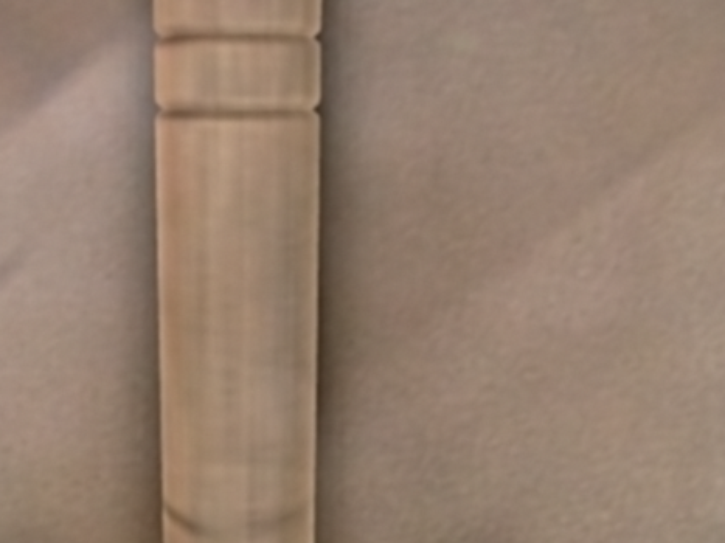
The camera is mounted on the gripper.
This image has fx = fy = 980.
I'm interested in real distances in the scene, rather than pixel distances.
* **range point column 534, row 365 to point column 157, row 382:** 4 cm.
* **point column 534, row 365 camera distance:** 12 cm.
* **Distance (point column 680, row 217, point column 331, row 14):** 5 cm.
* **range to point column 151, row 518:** 12 cm.
